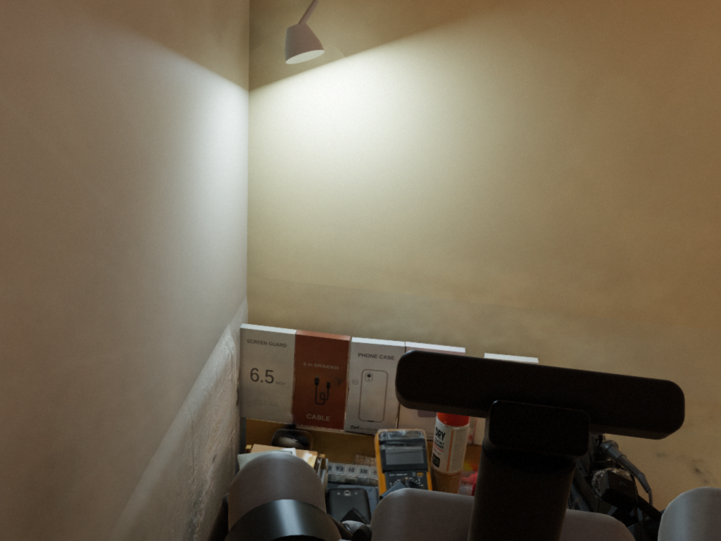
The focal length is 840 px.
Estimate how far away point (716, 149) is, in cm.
128.3
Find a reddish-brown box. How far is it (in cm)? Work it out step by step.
Location: (313, 366)
Opposite edges: (294, 378), (347, 381)
Size in pixels = sqrt((347 - 294)**2 + (381 - 378)**2) = 53 px
Real size ~ 9.4 cm
Depth = focal length * real size / size in pixels = 840 * 9.4 / 53 = 149.0 cm
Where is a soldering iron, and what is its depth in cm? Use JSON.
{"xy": [612, 449], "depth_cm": 133.9}
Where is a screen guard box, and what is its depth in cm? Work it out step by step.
Location: (260, 373)
Opposite edges: (239, 371), (294, 374)
Size in pixels = sqrt((294 - 239)**2 + (374 - 371)**2) = 55 px
Real size ~ 9.9 cm
Depth = focal length * real size / size in pixels = 840 * 9.9 / 55 = 151.2 cm
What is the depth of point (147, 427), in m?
1.025
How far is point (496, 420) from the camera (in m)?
0.504
